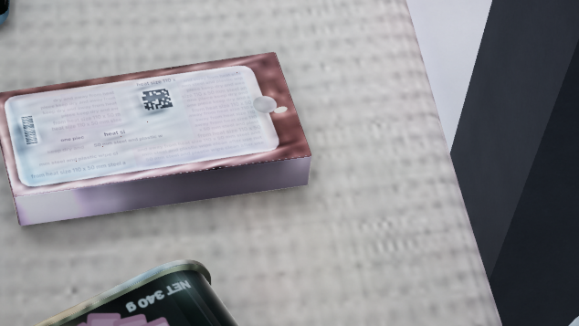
Question: How far away from the viewer does the spot at pixel column 92, row 110 sit? Report lengths in metres.
Answer: In this image, the depth of the spot at pixel column 92, row 110 is roughly 0.462 meters.

Question: How far is the spot at pixel column 381, row 325 from where the picture was taken? Report lengths in metres.
Answer: The spot at pixel column 381, row 325 is at a depth of 0.437 meters.

Question: From this vantage point, how far off is the spot at pixel column 163, row 209? Report lengths in metres.
Answer: Relative to the camera, the spot at pixel column 163, row 209 sits at a depth of 0.463 meters.

Question: I'm checking: the spot at pixel column 351, row 135 further than 0.24 meters from the camera? (yes/no)
Answer: Yes

Question: Is the spot at pixel column 367, row 60 nearer than 0.87 meters to the camera or not? (yes/no)
Answer: Yes

Question: How far back from the lens is the spot at pixel column 257, row 247? Report lengths in metres.
Answer: In camera coordinates, the spot at pixel column 257, row 247 has a depth of 0.455 meters.

Question: Tell me if the spot at pixel column 359, row 97 is beyond 1.1 meters from the camera. (yes/no)
Answer: No

